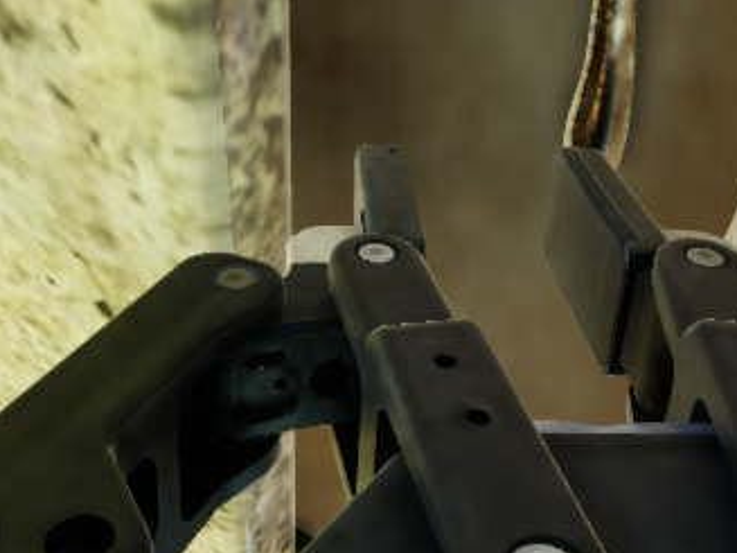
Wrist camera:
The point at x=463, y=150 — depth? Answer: 389 millimeters
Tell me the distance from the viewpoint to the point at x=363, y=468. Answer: 114 millimeters
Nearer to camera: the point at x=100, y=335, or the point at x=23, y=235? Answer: the point at x=100, y=335
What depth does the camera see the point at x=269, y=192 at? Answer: 206 millimeters
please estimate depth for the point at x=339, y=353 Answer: 125 millimeters
